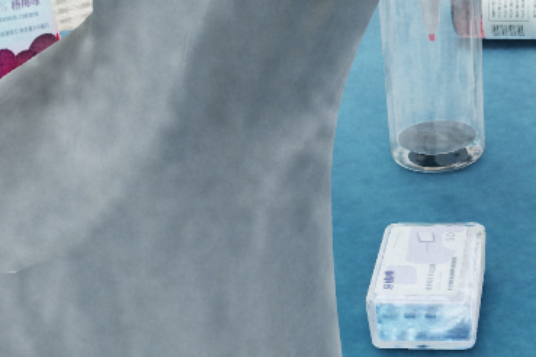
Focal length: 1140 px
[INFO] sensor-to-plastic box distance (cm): 61.1
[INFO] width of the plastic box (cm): 6.0
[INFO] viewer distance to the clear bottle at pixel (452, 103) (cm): 76.0
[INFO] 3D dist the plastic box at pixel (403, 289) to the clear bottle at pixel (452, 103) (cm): 20.3
